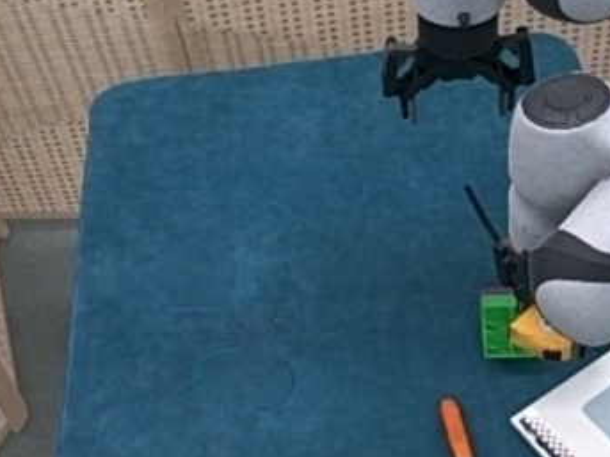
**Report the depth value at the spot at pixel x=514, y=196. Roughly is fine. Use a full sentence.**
The spot at pixel x=514, y=196 lies at roughly 1.0 metres from the camera.

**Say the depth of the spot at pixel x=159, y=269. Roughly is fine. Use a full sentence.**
In this image, the depth of the spot at pixel x=159, y=269 is roughly 1.5 metres.

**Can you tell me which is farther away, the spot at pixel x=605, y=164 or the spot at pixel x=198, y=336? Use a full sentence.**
Between the spot at pixel x=198, y=336 and the spot at pixel x=605, y=164, the one that lies farther from the camera is the spot at pixel x=198, y=336.

